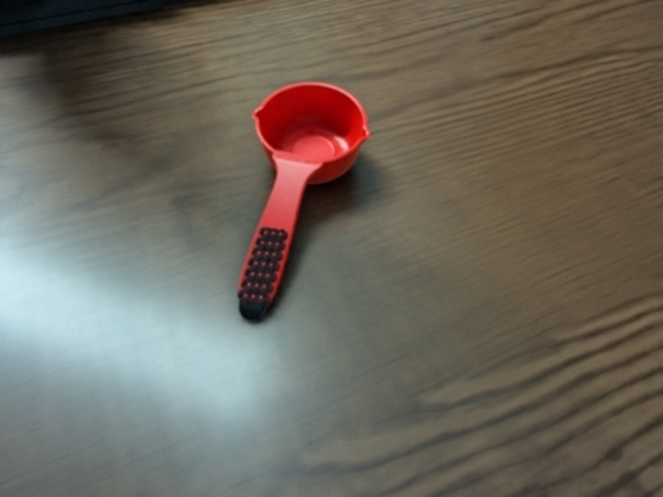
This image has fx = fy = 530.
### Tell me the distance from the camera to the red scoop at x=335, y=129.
It's 34.6 cm away.

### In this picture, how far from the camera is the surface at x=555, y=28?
Approximately 46.2 cm.

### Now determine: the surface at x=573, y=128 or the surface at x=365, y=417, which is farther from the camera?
The surface at x=573, y=128 is deeper.

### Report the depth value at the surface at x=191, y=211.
It's about 30.8 cm away.

